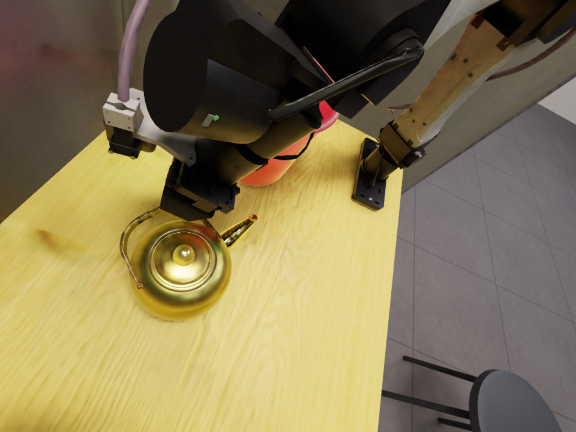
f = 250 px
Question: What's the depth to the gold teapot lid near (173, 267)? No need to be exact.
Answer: 28 cm or so.

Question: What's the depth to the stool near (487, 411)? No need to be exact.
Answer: 80 cm or so.

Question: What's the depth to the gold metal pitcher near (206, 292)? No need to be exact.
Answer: 29 cm or so.

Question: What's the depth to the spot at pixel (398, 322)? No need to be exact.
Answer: 137 cm or so.

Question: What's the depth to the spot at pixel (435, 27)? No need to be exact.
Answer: 17 cm or so.

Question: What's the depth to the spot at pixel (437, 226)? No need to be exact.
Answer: 183 cm or so.

